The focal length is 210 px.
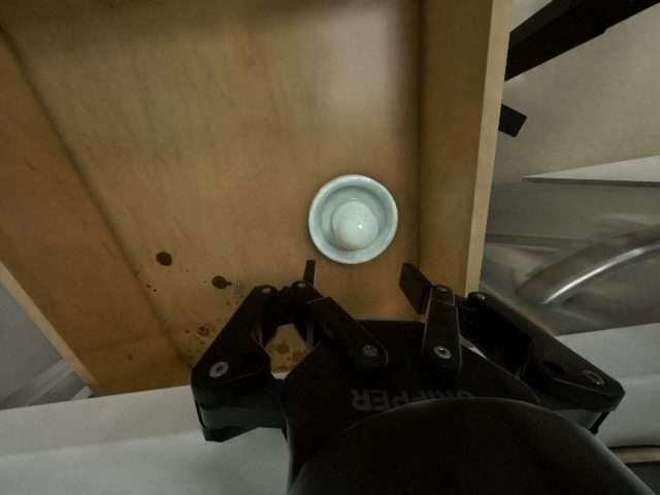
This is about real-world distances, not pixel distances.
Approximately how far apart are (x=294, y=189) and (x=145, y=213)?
177mm

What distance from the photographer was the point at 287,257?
0.263 meters

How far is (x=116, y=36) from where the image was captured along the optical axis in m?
0.184

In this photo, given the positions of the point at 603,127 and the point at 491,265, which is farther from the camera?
the point at 603,127

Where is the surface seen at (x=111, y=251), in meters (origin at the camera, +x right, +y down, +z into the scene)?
(-0.256, 0.004, 0.241)

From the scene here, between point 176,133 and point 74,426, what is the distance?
9.95 inches

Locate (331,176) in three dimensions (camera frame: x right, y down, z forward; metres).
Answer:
(0.002, -0.079, 0.230)

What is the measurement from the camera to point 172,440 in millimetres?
127

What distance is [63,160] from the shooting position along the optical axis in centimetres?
20.8

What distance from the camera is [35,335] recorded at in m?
0.227

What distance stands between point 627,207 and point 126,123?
786 millimetres

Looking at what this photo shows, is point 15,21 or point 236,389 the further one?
point 15,21

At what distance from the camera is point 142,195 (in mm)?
232

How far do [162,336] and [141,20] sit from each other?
0.350 metres

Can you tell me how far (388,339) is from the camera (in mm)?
83

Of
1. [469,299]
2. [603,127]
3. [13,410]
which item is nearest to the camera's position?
[469,299]

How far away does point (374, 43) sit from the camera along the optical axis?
0.190 metres

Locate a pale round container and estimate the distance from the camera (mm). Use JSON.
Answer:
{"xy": [365, 228], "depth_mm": 186}
